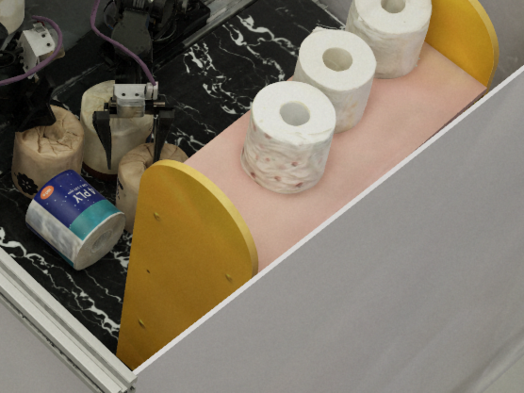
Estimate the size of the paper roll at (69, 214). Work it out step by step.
Real span ≈ 15.0 cm
Edges: (40, 189), (110, 250)
Span in the image = √((110 − 40)² + (250 − 189)²) = 93 px
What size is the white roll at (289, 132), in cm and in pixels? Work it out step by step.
Real span ≈ 15.1 cm
Edges: (275, 192), (301, 82)
Span in the image = √((301 − 275)² + (192 − 82)²) = 113 px
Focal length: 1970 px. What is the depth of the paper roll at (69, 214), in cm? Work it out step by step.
Distance = focal length × real span ÷ span in the image = 1970 × 15.0 ÷ 93 = 317.7 cm
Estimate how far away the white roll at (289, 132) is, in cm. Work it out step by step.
Distance = focal length × real span ÷ span in the image = 1970 × 15.1 ÷ 113 = 263.2 cm
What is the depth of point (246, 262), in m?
2.48
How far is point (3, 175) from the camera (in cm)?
310.1
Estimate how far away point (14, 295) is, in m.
1.84
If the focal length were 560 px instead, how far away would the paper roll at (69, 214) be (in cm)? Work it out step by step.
Distance = focal length × real span ÷ span in the image = 560 × 15.0 ÷ 93 = 90.3 cm
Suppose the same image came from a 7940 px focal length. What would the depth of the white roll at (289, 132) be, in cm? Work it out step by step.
Distance = focal length × real span ÷ span in the image = 7940 × 15.1 ÷ 113 = 1061.0 cm
